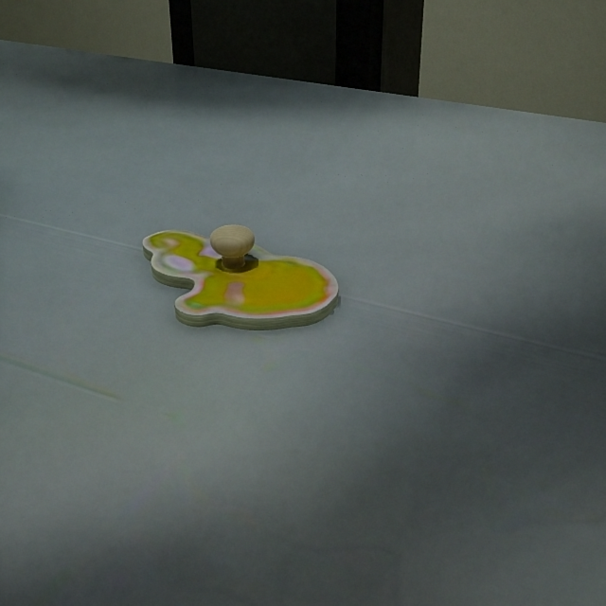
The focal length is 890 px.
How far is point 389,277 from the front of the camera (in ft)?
0.880

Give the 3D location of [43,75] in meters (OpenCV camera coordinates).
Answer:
(-0.137, -0.120, 0.472)

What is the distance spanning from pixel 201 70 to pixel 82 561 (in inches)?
14.07

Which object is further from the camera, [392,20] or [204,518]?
[392,20]

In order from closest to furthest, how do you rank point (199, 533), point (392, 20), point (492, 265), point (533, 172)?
1. point (199, 533)
2. point (492, 265)
3. point (533, 172)
4. point (392, 20)

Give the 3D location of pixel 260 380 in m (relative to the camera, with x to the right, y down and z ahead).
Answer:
(-0.010, 0.019, 0.220)

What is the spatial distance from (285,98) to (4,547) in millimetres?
304

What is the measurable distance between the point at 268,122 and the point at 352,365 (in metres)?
0.201

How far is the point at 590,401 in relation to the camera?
0.697 feet

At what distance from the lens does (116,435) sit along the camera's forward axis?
0.201 metres

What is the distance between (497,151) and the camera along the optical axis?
0.366 metres

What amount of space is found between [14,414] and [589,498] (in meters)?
0.129

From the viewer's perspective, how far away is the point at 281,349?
233 millimetres

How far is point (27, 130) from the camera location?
0.391 m

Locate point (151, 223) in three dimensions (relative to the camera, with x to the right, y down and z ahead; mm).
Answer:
(-51, -27, 303)

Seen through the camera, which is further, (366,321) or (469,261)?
(469,261)

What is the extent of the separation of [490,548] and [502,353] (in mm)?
71

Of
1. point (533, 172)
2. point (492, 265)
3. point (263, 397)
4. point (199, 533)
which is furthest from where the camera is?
point (533, 172)

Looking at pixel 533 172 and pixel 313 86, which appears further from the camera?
pixel 313 86

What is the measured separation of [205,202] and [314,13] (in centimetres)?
25.7

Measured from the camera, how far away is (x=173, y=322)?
245 millimetres

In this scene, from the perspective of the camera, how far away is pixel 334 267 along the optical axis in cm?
27.4

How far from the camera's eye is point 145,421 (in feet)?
0.675
